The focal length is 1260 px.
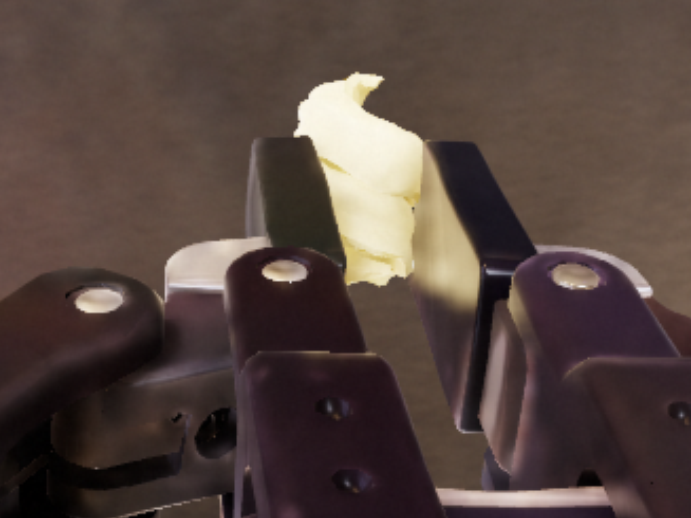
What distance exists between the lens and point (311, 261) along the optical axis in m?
0.124

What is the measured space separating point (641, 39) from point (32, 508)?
7.76 inches

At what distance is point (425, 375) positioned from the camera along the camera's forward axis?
308 millimetres

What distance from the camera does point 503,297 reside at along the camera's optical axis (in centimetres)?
13.5

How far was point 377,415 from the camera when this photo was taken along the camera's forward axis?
0.308 ft

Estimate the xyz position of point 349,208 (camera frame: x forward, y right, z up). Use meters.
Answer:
(0.163, 0.000, 0.007)

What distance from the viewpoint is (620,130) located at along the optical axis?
0.287 meters

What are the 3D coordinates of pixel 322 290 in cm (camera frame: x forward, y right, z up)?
(11.8, -0.2, -0.3)

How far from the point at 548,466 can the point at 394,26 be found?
0.173 meters

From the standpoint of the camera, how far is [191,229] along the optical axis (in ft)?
0.940

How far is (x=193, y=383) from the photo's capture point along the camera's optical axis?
11.6cm

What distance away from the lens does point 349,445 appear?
0.296ft

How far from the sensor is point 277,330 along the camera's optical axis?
0.365ft

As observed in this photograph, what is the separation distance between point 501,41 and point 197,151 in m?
0.071

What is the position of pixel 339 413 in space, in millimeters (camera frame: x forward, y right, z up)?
(95, -1, -12)
